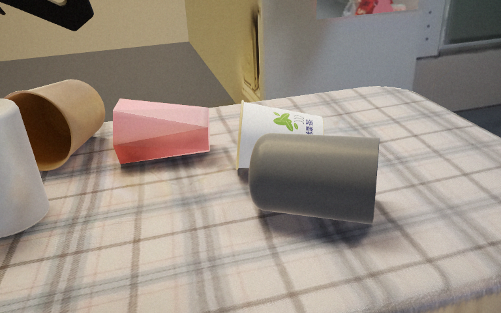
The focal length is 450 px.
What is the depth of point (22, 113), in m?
0.51
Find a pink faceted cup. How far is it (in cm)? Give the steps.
Pixel: (131, 143)
Edges: (113, 131), (210, 131)
Size in pixels = 210 - 113 = 97 px
Physical size ≈ 10.1 cm
Distance from the camera = focal length · physical size / size in pixels = 450 · 10.1 / 97 = 46.9 cm
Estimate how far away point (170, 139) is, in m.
0.47
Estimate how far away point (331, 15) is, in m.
1.53
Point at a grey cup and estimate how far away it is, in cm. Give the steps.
Pixel: (328, 169)
Edges: (248, 171), (376, 181)
Size in pixels = √((376 - 248)² + (181 - 171)²) = 128 px
Physical size ≈ 10.2 cm
Distance from the camera = focal length · physical size / size in pixels = 450 · 10.2 / 128 = 35.9 cm
